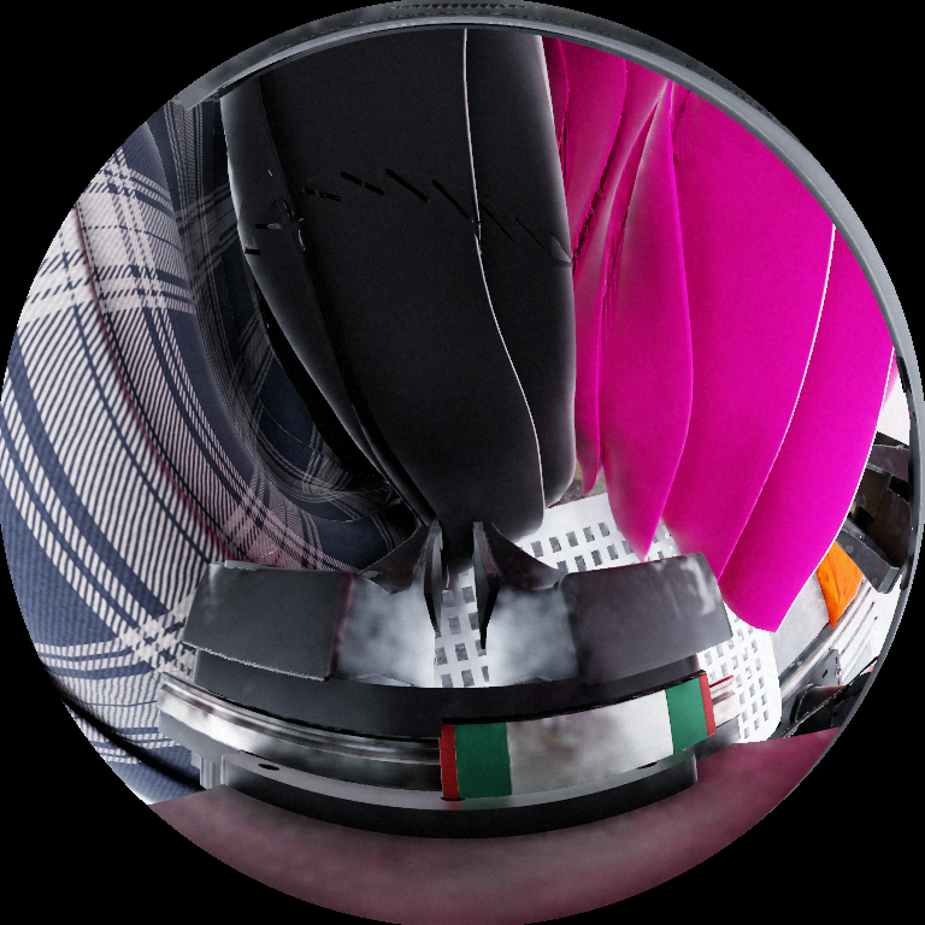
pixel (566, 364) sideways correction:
38 mm to the right.
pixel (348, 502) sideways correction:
60 mm to the left.
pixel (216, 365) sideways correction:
85 mm to the left.
